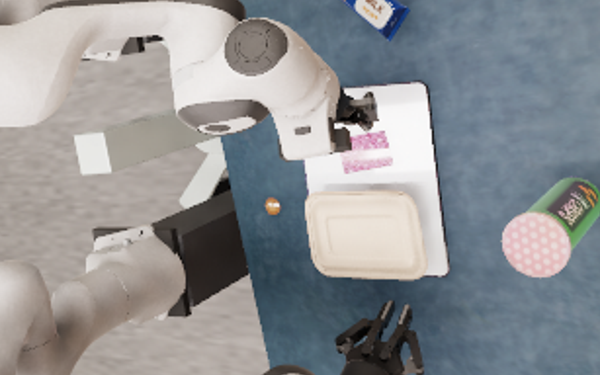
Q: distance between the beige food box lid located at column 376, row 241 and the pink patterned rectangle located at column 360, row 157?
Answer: About 0.13 meters
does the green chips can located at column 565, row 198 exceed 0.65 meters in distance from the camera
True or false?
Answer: True
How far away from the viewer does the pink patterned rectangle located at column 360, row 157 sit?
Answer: About 1.31 meters
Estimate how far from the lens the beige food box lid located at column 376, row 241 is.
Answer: About 1.29 meters
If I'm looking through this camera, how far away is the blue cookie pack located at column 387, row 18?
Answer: About 1.21 meters
